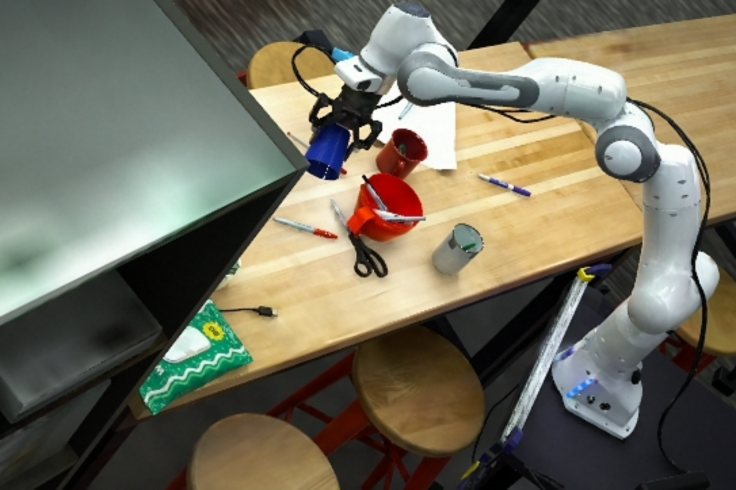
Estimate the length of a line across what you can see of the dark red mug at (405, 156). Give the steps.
Real size: about 7.9 cm
Endpoints: (386, 144), (417, 165)
Size in pixels = sqrt((417 - 386)^2 + (165 - 144)^2) = 37 px
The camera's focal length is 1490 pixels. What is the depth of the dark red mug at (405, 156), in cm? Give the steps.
Depth = focal length * real size / size in pixels = 1490 * 7.9 / 37 = 318.1 cm
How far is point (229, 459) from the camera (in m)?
2.950
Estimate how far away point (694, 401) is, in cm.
330.6
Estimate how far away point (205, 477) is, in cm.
289.8
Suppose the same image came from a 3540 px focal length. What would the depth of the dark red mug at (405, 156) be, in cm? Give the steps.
Depth = focal length * real size / size in pixels = 3540 * 7.9 / 37 = 755.8 cm
